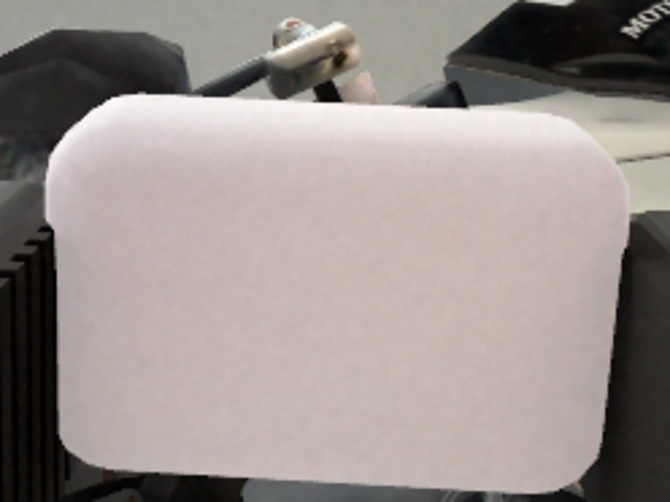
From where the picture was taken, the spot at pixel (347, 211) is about ten centimetres away.
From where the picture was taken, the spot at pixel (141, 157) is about ten centimetres away.
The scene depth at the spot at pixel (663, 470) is eight centimetres.
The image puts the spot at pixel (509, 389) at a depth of ten centimetres.
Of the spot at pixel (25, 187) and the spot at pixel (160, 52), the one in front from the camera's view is the spot at pixel (25, 187).
